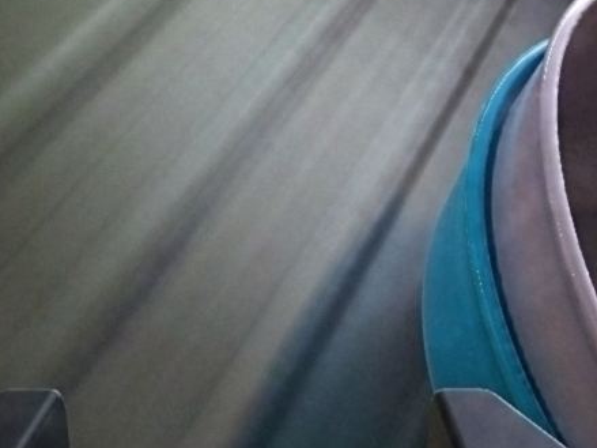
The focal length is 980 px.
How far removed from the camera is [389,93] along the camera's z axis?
0.204 m

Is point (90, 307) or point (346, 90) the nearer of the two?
point (90, 307)

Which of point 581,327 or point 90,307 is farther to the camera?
point 90,307

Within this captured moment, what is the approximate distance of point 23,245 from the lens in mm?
150

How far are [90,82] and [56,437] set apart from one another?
111 millimetres

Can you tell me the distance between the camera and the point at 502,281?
13.4 cm

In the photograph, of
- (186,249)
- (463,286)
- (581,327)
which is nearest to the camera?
(581,327)

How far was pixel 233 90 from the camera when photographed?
18.5 centimetres

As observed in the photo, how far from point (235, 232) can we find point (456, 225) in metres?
0.040

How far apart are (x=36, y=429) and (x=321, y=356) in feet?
0.341

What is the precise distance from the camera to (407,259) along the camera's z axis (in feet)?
0.603

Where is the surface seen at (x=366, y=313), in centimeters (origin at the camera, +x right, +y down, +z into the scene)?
(1.2, 1.6, 17.3)

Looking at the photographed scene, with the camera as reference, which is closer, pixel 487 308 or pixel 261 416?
pixel 487 308

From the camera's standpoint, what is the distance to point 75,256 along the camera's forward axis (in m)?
0.153

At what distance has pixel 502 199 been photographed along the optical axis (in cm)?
13.7

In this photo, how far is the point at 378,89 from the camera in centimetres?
20.3

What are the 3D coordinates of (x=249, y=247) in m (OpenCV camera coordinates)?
(-0.008, 0.004, 0.169)

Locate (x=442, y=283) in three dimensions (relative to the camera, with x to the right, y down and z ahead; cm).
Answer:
(2.2, 0.9, 15.1)

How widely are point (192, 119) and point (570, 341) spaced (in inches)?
3.32

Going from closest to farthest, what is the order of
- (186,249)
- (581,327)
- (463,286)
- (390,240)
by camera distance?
1. (581,327)
2. (463,286)
3. (186,249)
4. (390,240)

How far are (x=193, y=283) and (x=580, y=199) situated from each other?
0.077m

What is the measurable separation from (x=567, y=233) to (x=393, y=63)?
0.322 ft

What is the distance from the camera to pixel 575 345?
11.9cm
